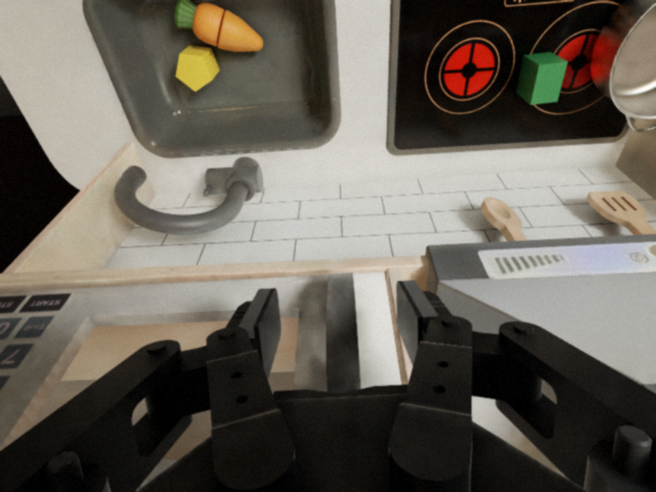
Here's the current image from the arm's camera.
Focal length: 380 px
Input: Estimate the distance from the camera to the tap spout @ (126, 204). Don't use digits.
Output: three hundred fifty-seven millimetres
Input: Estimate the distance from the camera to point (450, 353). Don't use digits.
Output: eighty-six millimetres
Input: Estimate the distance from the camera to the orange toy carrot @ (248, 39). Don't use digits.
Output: four hundred six millimetres
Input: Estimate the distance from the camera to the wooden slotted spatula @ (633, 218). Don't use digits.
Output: three hundred fifty-six millimetres
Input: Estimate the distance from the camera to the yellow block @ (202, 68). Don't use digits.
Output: four hundred fourteen millimetres
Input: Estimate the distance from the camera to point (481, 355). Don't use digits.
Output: one hundred four millimetres
